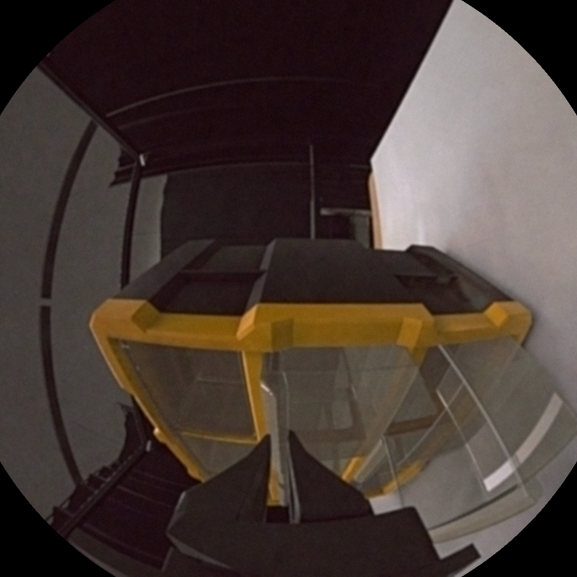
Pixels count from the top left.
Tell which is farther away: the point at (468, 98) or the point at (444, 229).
Checking the point at (468, 98) against the point at (444, 229), the farther from the camera turns out to be the point at (444, 229).
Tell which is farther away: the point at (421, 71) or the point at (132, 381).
Checking the point at (421, 71) against the point at (132, 381), the farther from the camera turns out to be the point at (421, 71).
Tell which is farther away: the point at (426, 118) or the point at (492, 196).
Checking the point at (426, 118) against the point at (492, 196), the farther from the camera turns out to be the point at (426, 118).
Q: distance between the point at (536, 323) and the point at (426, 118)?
Between the point at (536, 323) and the point at (426, 118), the distance is 288 millimetres.
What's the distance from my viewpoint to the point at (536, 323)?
The picture puts the point at (536, 323) at a depth of 102 millimetres.
